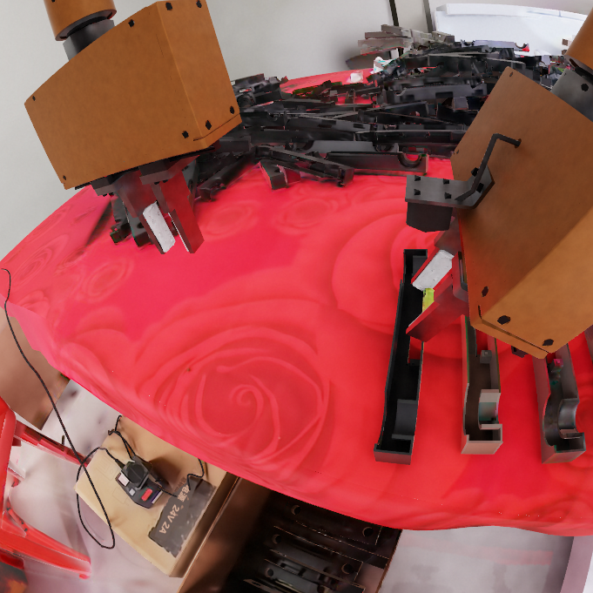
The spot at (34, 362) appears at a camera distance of 93 centimeters.
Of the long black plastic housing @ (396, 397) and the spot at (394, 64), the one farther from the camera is the spot at (394, 64).
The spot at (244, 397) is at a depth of 27 centimeters.
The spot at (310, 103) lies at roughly 78 centimeters from the camera.
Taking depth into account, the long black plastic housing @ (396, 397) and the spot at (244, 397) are 12 centimeters apart.
